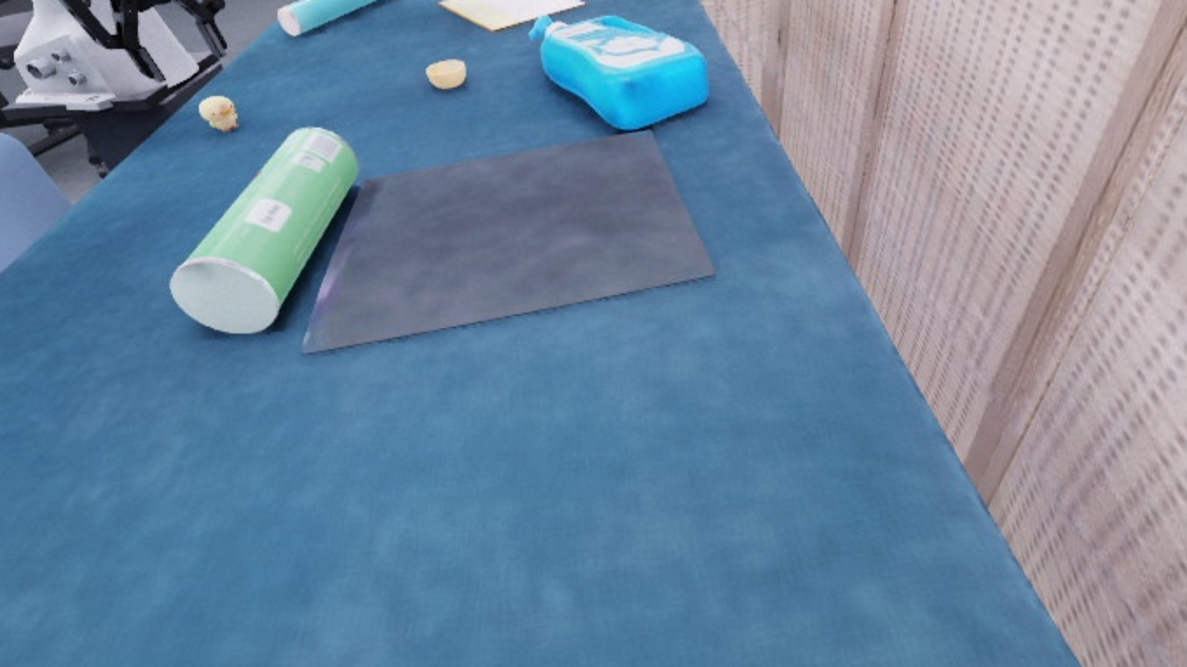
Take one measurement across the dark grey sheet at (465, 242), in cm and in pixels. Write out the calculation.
Physical size ~ 29.8 cm
Opposite edges: (326, 269), (682, 202)
Apparent size = sqrt((682 - 326)**2 + (269 - 202)**2) = 362 px
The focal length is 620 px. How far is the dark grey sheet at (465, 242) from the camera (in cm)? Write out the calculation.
Depth = focal length * physical size / apparent size = 620 * 29.8 / 362 = 51.0 cm
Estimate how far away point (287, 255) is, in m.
0.459
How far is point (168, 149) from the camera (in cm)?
71.1
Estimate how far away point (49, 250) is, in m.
0.567
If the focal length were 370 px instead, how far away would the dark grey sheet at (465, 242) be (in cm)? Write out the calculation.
Depth = focal length * physical size / apparent size = 370 * 29.8 / 362 = 30.5 cm
